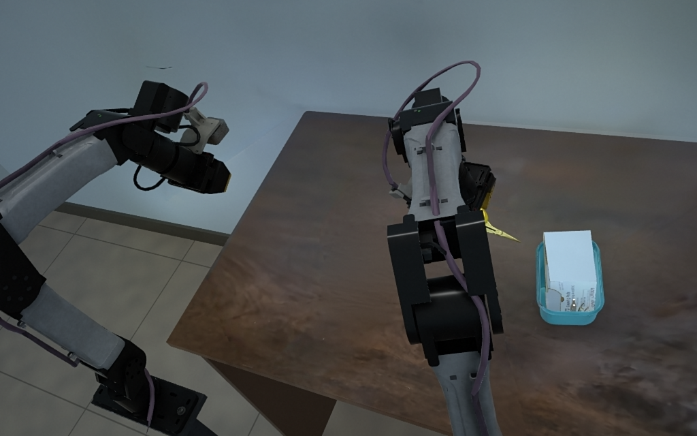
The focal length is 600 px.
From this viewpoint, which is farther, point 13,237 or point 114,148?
point 114,148

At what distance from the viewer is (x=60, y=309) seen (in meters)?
0.832

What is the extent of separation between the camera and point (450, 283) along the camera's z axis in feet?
1.884

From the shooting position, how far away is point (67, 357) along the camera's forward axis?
870 mm

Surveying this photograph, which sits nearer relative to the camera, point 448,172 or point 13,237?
point 448,172

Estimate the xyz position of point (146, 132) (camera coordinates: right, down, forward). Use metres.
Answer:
(-0.294, -0.124, 0.873)

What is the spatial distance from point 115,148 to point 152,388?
16.38 inches

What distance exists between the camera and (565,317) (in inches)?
35.09

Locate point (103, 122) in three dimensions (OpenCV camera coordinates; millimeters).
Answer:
(-344, -134, 840)

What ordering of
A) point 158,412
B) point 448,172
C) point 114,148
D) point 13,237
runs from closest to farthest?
point 448,172, point 13,237, point 114,148, point 158,412

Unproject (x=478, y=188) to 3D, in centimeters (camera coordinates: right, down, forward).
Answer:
(18.6, -4.2, 86.0)

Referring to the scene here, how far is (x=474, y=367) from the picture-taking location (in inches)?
23.16

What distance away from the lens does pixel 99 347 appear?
35.46 inches

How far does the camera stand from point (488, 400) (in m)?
0.610

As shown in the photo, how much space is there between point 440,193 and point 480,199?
0.283 m

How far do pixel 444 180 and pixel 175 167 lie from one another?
509mm

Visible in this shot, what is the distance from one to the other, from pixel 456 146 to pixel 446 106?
64 millimetres

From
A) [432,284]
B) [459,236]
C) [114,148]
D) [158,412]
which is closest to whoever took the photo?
[459,236]

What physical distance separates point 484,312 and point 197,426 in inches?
31.23

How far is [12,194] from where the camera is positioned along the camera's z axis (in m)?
0.748

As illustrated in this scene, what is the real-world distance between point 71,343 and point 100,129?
310mm

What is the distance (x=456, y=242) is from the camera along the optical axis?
0.572 metres

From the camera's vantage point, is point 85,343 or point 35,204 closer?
point 35,204
